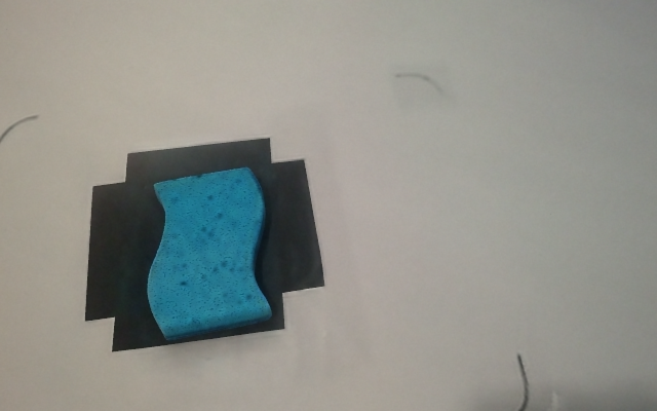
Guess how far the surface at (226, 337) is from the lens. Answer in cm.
38.9
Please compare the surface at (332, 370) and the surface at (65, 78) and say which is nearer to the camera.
surface at (332, 370)
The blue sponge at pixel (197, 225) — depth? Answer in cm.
41.5
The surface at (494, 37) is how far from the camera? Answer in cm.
55.0
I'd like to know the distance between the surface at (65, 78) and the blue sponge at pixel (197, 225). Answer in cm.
19.5
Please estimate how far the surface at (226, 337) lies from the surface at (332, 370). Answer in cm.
6.8
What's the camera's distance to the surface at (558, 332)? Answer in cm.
39.6
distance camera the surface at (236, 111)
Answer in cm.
49.5
